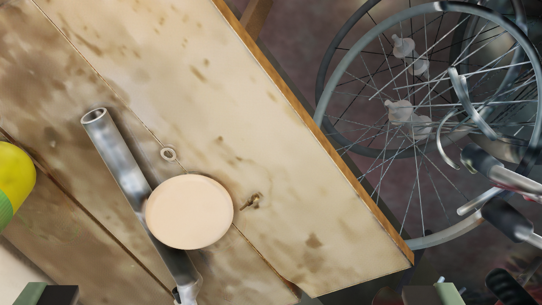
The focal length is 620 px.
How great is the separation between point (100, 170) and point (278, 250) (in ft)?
0.682

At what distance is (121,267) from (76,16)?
12.95 inches

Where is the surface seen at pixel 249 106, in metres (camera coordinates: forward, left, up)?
(0.559, 0.020, 0.042)

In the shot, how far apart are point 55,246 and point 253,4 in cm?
86.7

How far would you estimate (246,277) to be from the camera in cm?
70.8

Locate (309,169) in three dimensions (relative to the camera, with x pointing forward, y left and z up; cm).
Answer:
(59.1, -3.7, -1.6)

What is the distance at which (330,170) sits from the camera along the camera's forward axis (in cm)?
58.7

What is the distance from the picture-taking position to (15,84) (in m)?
0.598

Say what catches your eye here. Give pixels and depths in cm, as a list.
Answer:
- tan disc [192,223]: 63.2 cm
- grey seatpost [100,120]: 57.6 cm

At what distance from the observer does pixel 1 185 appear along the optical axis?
600mm

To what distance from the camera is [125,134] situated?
0.610 metres

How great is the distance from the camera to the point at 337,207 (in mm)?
614

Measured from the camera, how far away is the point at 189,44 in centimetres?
53.1

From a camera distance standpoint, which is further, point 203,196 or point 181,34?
point 203,196

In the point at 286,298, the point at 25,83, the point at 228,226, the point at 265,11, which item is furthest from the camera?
the point at 265,11

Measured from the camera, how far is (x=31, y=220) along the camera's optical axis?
72.2cm

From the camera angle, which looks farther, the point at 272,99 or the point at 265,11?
the point at 265,11

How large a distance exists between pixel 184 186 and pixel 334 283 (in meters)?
0.206
